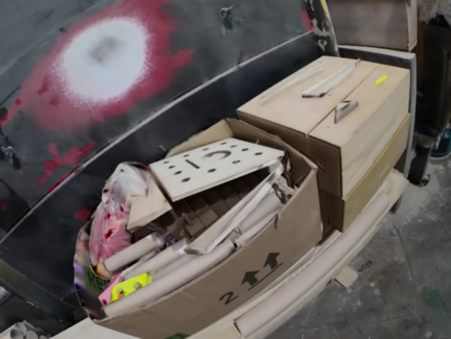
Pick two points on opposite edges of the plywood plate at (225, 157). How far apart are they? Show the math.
Real size ~ 14.9 cm
Edges: (159, 183), (267, 147)
Apparent size = sqrt((267 - 159)**2 + (183 - 147)**2) = 114 px
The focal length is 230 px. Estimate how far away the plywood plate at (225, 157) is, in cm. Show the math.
Depth = focal length * real size / apparent size = 230 * 14.9 / 114 = 30.1 cm
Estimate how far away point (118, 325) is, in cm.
19.8
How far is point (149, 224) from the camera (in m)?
0.30
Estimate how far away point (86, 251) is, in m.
0.30
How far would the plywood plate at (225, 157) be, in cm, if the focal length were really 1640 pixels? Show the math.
Depth = focal length * real size / apparent size = 1640 * 14.9 / 114 = 214.4 cm
